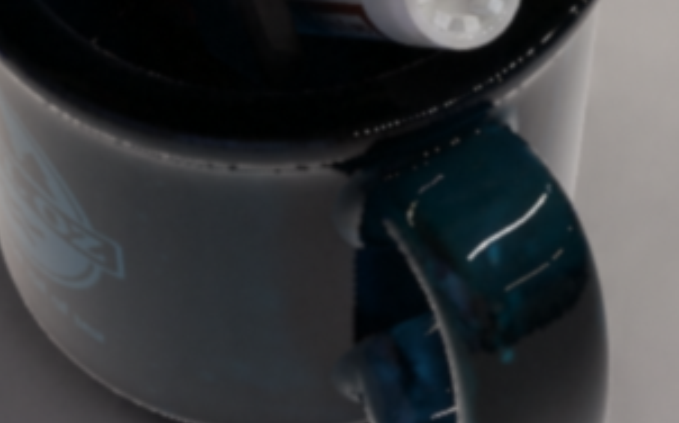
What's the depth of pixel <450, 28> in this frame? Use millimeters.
Around 514 millimetres
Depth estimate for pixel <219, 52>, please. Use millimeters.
Around 547 millimetres
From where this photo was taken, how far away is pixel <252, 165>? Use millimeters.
Around 515 millimetres
